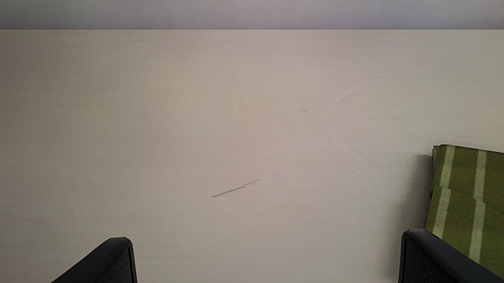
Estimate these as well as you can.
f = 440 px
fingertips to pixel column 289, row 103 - 38.6 centimetres.
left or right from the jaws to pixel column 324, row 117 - Right.
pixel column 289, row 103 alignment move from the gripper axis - 3.6 centimetres right, 5.2 centimetres down.
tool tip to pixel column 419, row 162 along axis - 28.4 centimetres.
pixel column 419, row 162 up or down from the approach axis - Down.
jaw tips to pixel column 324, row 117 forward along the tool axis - 35.5 centimetres.
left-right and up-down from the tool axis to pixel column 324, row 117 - 7.2 centimetres right, 6.1 centimetres down.
